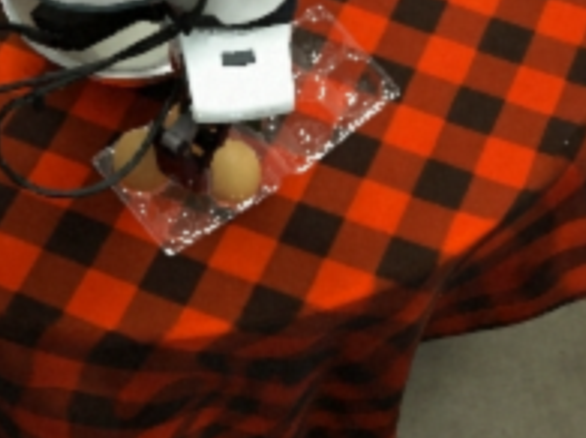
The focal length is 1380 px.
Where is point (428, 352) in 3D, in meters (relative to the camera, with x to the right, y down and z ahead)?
(0.183, 0.182, 1.858)

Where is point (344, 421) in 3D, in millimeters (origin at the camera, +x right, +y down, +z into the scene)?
(50, 201, 1357)

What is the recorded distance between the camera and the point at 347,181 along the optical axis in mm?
1118

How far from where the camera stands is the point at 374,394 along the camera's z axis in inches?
50.30

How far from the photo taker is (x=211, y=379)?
1.16 metres

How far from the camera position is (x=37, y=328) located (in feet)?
3.44

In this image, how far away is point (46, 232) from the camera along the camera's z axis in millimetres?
1089

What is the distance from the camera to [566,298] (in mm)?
1292

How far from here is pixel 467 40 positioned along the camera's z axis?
119.0 cm

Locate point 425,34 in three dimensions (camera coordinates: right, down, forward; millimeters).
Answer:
(114, -159, 1192)

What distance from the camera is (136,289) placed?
1.07m

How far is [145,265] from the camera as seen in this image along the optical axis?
42.38 inches
